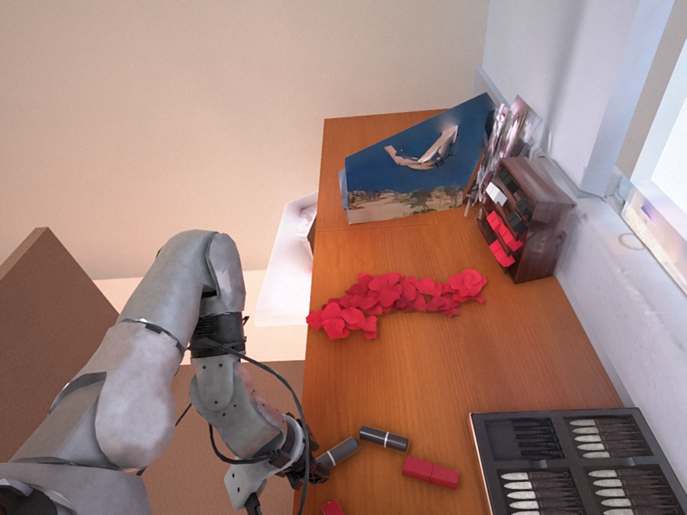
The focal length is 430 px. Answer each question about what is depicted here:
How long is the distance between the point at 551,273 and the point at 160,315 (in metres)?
0.754

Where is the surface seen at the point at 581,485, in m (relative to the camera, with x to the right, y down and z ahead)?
(0.308, 0.296, 0.556)

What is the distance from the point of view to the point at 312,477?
1.761 ft

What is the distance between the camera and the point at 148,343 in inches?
13.87

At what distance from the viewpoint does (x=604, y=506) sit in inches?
21.45

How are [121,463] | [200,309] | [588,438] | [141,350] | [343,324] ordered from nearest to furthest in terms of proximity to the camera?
[121,463]
[141,350]
[200,309]
[588,438]
[343,324]

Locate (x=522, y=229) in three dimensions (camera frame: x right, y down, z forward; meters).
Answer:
(0.336, -0.053, 0.804)

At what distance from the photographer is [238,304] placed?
470mm

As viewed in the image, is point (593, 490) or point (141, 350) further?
point (593, 490)

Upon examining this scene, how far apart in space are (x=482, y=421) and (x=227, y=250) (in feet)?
1.462

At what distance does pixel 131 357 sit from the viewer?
0.336 metres

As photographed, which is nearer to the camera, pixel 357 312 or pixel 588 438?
pixel 588 438

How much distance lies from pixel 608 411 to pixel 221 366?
1.824ft

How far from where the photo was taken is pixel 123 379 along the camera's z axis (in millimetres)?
321

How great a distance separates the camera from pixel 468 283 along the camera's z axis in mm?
844

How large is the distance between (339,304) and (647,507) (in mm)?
541

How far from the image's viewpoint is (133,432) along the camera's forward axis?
1.018ft
